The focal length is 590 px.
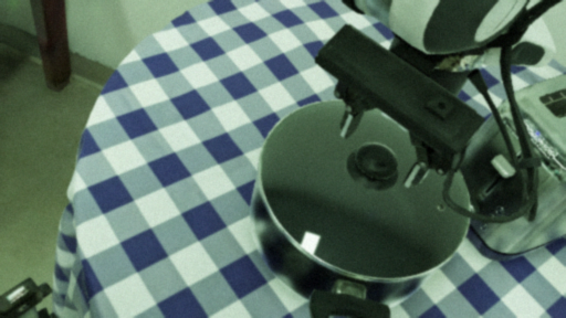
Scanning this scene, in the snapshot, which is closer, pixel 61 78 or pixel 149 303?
pixel 149 303

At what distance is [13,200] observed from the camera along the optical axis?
151.4 cm

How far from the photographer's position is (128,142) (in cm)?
77.2

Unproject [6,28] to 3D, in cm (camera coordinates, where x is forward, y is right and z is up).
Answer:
(173.1, -81.2, 38.4)

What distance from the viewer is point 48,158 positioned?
161.2 cm

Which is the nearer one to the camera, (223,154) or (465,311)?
(465,311)

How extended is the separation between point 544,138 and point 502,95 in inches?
13.29

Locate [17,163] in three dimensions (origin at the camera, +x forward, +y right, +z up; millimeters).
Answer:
(1582, -713, -13)

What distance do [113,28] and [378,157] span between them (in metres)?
1.17

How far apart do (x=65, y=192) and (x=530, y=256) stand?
118.7 cm

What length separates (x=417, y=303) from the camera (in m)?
0.71

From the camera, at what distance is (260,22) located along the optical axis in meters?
0.98

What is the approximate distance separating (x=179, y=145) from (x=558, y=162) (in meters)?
0.46

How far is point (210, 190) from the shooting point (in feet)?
2.47

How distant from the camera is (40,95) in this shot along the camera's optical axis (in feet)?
5.71

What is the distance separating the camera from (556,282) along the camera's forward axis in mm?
773

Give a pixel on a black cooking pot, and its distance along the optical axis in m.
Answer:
[327, 289], 0.627 m

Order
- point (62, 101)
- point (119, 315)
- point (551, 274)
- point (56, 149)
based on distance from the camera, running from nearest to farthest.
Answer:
point (119, 315) < point (551, 274) < point (56, 149) < point (62, 101)
